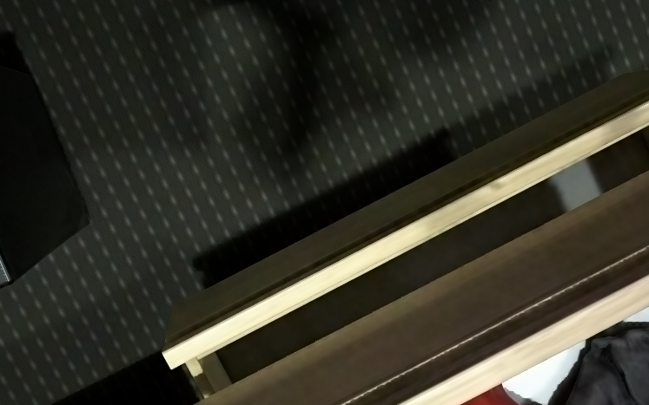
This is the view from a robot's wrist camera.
[request] depth of the point at <554, 48>
Round it.
[reply] Relative to the camera, the point at <554, 48> sits at a depth of 124 cm.
[request] depth of the point at <207, 320>
Round it.
[reply] Relative to the camera, the point at <207, 320> sits at a depth of 76 cm.
[request] depth of the point at <169, 334>
Round it.
[reply] Relative to the camera, the point at <169, 334> sits at a depth of 77 cm.
[request] depth of the point at <174, 184>
Round it.
[reply] Relative to the camera, the point at <174, 184> sits at a depth of 118 cm.
[request] depth of the point at <454, 263>
Round it.
[reply] Relative to the camera, the point at <454, 263> sits at a depth of 93 cm.
[request] depth of the point at <375, 139>
Round it.
[reply] Relative to the camera, the point at <375, 139> sits at a depth of 122 cm.
